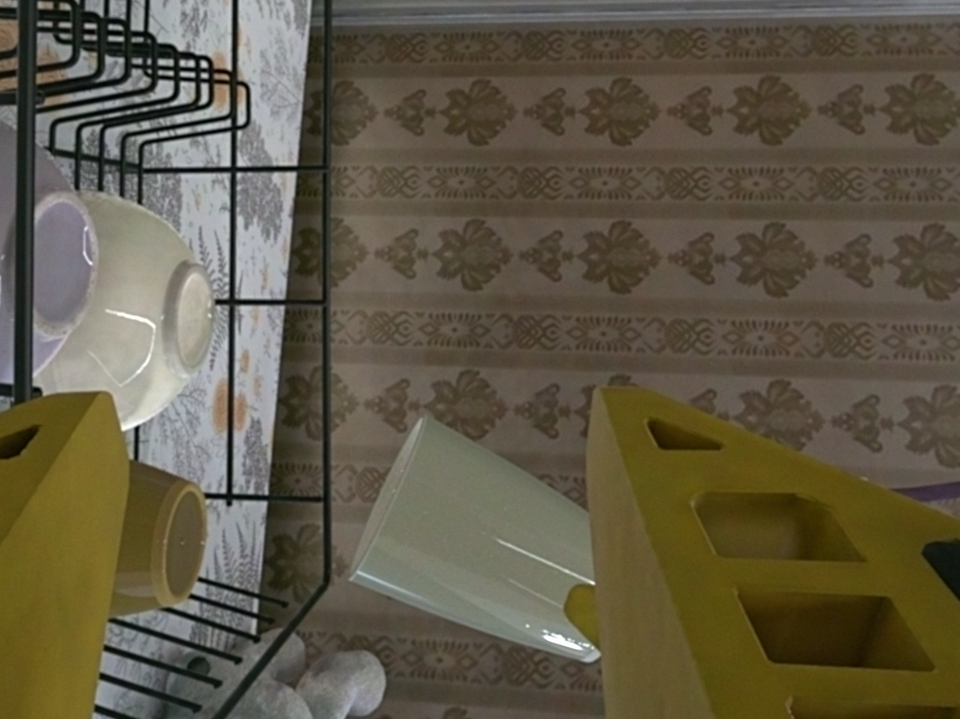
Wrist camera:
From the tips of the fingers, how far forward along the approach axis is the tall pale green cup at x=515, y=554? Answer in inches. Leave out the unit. 7.7
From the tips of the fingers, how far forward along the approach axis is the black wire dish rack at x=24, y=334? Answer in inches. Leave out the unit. 5.5
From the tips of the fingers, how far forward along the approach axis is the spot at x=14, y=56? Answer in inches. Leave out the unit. 9.2
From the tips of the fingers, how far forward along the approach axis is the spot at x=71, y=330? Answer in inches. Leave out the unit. 7.6
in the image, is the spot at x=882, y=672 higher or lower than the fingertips lower
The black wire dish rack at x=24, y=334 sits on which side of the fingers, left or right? left
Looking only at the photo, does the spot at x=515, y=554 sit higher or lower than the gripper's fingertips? lower
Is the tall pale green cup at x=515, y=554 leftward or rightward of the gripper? right
